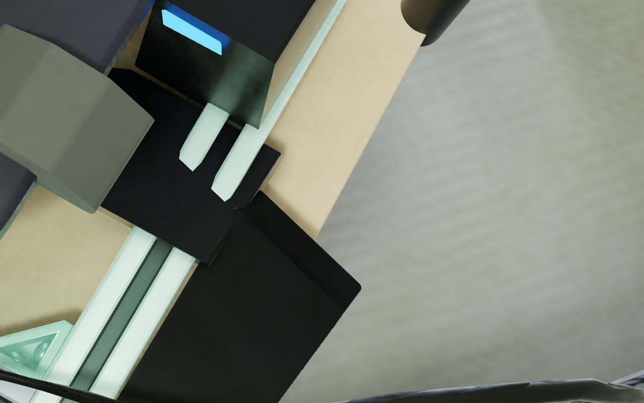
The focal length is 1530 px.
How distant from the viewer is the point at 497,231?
1.721 m

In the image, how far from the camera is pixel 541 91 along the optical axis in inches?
69.58

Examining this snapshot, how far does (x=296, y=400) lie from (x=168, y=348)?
83.2 cm

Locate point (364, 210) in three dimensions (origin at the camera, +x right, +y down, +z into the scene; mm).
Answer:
(47, 10, 1696)

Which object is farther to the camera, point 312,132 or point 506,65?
point 506,65

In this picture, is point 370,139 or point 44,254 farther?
point 370,139

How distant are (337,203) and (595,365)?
1.119ft

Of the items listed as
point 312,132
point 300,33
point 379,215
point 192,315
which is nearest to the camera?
point 300,33

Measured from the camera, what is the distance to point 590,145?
69.48 inches

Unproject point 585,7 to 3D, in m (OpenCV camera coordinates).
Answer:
(0.310, -0.228, 1.801)

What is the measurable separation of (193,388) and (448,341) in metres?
0.893

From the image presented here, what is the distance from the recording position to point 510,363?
5.547 feet

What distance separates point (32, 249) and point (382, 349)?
852 mm

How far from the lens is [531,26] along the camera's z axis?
1782 mm

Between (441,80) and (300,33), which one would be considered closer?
(300,33)

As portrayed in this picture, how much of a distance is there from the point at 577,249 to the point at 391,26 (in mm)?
863

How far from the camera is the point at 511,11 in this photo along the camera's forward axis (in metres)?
1.782

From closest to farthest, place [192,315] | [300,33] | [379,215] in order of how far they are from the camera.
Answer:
[300,33] < [192,315] < [379,215]

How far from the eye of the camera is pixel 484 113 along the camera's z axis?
1748mm

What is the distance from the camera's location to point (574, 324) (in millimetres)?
1715

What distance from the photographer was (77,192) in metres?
0.655

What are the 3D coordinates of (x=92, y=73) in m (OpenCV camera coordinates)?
(-0.099, -0.055, 0.659)

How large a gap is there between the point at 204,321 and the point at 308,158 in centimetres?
12.8
